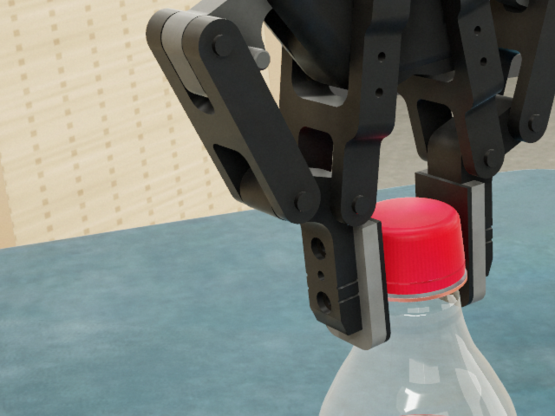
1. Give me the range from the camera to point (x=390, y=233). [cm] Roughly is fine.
around 33 centimetres
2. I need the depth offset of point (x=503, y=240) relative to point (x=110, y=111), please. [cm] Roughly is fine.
around -59 centimetres
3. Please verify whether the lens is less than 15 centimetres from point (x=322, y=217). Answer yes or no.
no
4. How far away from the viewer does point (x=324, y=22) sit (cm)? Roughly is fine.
around 30 centimetres
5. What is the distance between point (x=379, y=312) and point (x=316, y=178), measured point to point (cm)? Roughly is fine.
around 4 centimetres
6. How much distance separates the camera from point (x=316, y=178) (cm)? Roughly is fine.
around 32 centimetres
